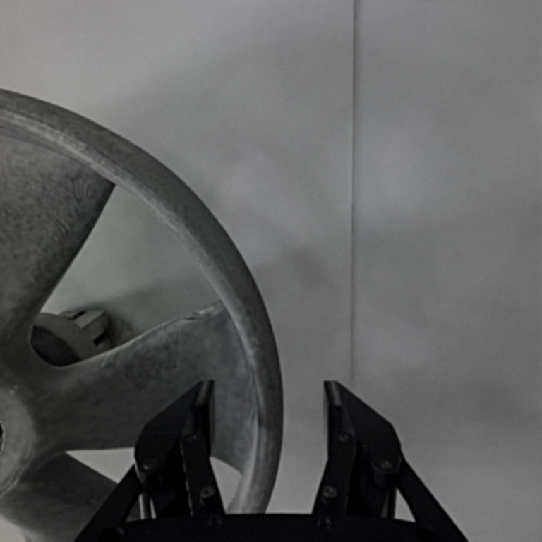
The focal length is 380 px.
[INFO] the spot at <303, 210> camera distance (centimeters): 26.8
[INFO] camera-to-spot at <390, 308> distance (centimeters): 28.5
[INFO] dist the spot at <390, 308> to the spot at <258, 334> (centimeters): 16.0
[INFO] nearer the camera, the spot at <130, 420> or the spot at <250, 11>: spot at <130, 420>
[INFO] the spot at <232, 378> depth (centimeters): 19.2
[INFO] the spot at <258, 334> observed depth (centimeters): 15.8
